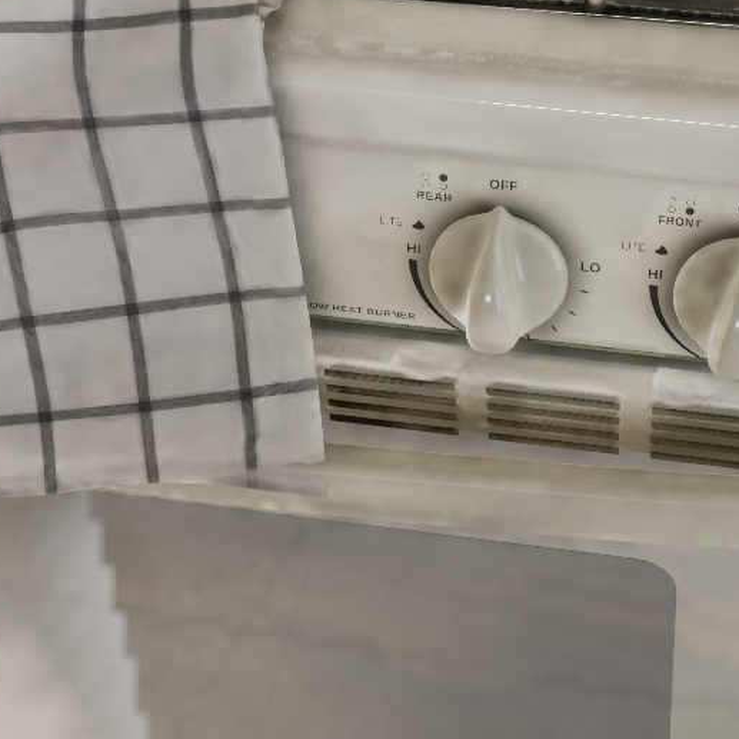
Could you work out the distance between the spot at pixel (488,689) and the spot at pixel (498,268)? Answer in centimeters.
30.3 cm
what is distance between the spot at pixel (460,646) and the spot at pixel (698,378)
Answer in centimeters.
23.1 cm
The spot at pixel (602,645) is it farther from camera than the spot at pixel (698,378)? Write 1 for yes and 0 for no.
1
